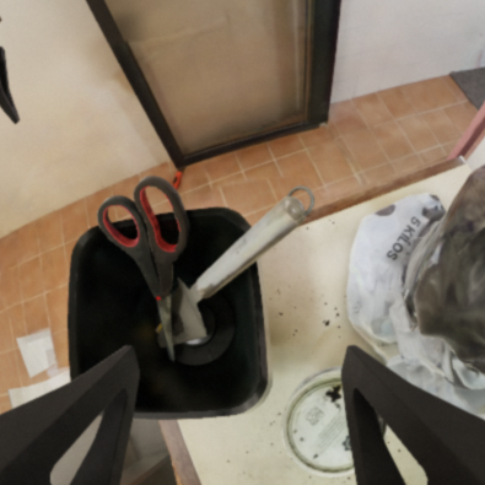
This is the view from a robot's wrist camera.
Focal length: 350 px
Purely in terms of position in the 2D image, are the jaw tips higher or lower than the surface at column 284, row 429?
higher
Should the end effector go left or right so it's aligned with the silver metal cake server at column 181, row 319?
left
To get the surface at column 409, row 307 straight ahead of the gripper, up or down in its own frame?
down
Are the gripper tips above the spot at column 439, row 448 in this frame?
yep
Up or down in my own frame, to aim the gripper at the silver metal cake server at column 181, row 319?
down
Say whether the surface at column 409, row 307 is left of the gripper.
nope
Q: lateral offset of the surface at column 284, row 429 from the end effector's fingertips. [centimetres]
right: 3.4
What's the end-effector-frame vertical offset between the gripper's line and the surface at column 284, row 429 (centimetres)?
down: 16.3
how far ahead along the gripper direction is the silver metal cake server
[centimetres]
19.9
